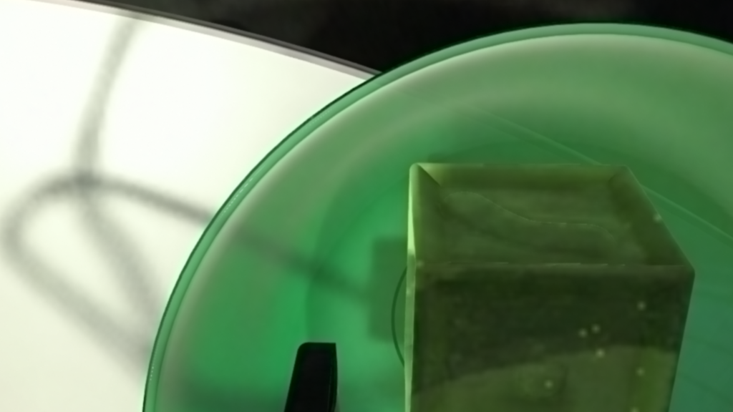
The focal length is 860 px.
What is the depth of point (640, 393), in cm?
17.6
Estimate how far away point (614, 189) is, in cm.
19.9
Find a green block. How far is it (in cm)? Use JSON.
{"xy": [586, 347], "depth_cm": 17.2}
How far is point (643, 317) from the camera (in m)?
0.169
